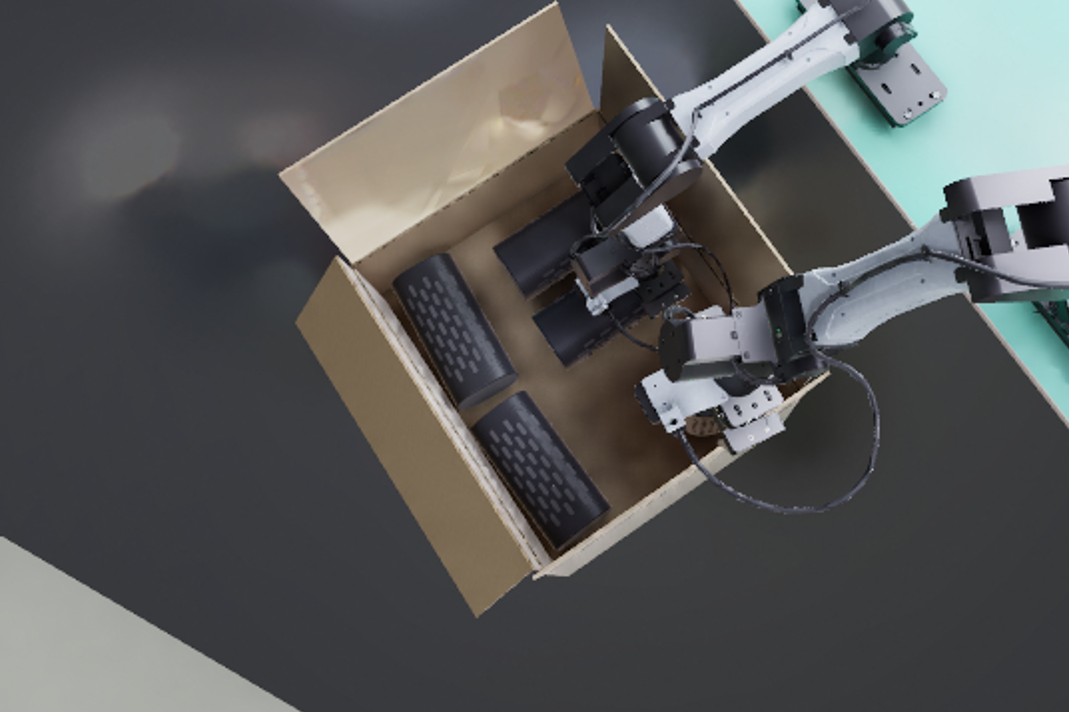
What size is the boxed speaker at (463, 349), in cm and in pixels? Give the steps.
Physical size ≈ 21.5 cm
Endpoints: (416, 263), (490, 396)
Size in pixels = √((490 − 416)² + (396 − 263)²) = 152 px
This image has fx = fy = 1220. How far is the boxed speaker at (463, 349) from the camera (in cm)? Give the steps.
Depth = focal length × physical size ÷ size in pixels = 1220 × 21.5 ÷ 152 = 172.6 cm
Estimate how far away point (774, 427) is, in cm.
123.9
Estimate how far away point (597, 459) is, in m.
1.740
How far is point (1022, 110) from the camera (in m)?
1.354
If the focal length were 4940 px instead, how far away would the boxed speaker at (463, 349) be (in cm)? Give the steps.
Depth = focal length × physical size ÷ size in pixels = 4940 × 21.5 ÷ 152 = 698.8 cm
